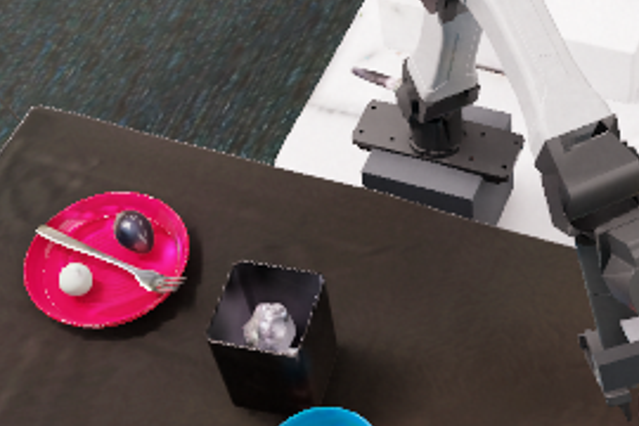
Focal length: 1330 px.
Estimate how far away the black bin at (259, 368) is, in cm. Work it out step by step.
Actual size: about 15.4 cm
Opposite edges: (260, 411), (284, 267)
Size in pixels = sqrt((284 - 260)^2 + (411 - 267)^2) = 146 px
Depth = focal length * actual size / size in pixels = 1330 * 15.4 / 146 = 140.3 cm
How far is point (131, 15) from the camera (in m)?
2.580
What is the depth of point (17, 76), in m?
2.504
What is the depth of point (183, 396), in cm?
139.8
